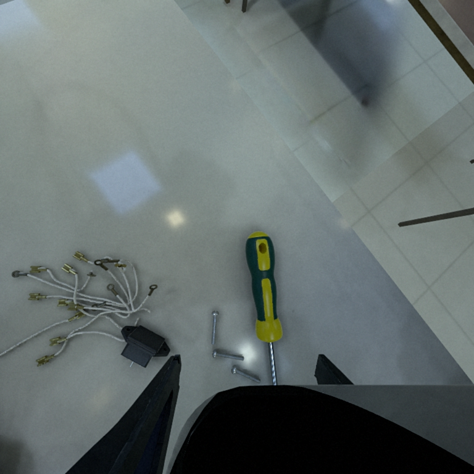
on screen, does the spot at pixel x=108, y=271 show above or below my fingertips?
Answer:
Above.
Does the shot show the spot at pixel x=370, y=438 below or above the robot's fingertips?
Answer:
Below.
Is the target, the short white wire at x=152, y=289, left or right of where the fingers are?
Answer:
left
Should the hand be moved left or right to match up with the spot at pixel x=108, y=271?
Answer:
left
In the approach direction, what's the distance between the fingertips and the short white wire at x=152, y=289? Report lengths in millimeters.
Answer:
61
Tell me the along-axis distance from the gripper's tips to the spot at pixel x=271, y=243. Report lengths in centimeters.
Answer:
9.3
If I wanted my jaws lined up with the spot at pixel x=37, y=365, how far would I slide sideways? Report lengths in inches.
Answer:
7.5 left
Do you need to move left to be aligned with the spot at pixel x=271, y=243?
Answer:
No.
